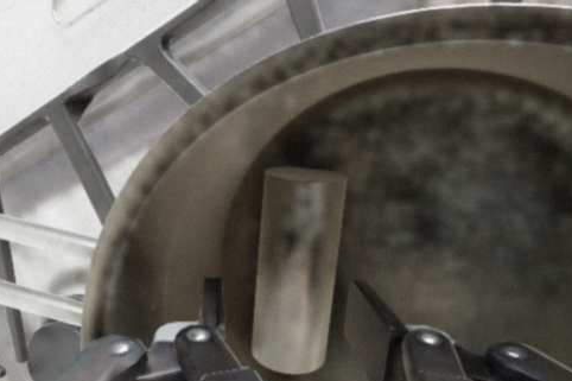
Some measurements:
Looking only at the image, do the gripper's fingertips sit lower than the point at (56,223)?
Yes.
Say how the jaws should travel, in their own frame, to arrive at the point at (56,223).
The gripper should go 13.7 cm to the left, 2.8 cm down and 19.4 cm forward.
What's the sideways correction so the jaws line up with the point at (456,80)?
6.1 cm to the right.
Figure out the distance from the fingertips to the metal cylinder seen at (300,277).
It measures 1.5 cm.
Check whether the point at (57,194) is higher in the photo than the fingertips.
Yes.
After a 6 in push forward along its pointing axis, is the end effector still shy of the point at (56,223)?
yes
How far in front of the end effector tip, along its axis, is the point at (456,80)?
Approx. 1.6 cm.
